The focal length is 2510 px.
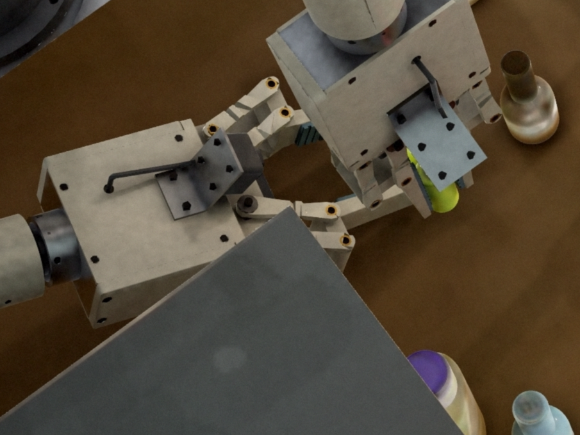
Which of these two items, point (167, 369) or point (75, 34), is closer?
point (167, 369)

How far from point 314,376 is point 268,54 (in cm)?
43.1

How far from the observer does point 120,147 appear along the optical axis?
4.177ft

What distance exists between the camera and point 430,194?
125.3 cm

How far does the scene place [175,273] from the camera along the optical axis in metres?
1.246

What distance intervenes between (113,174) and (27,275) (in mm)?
66

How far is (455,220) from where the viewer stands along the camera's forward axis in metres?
1.326

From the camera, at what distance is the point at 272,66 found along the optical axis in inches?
54.47

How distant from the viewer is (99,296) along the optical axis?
4.053 feet

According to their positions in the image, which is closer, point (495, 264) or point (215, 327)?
point (215, 327)

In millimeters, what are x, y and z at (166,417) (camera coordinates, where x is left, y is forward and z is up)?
(49, 991, -79)

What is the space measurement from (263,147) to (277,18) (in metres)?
0.101

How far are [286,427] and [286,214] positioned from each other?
9.0 cm

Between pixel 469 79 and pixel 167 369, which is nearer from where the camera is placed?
pixel 167 369

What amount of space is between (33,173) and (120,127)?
55 mm

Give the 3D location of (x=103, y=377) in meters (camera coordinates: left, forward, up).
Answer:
(0.075, 1.003, -0.064)

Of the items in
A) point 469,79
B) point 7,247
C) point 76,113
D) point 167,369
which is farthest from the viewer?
point 76,113

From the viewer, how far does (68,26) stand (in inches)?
59.20

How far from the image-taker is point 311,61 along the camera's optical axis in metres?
1.086

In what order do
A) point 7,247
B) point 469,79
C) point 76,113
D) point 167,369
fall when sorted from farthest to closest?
point 76,113 > point 7,247 > point 469,79 > point 167,369

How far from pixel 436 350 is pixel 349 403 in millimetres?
329

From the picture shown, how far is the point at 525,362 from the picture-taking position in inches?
50.74

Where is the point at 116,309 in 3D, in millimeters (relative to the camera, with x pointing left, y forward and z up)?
(87, 1255, -46)
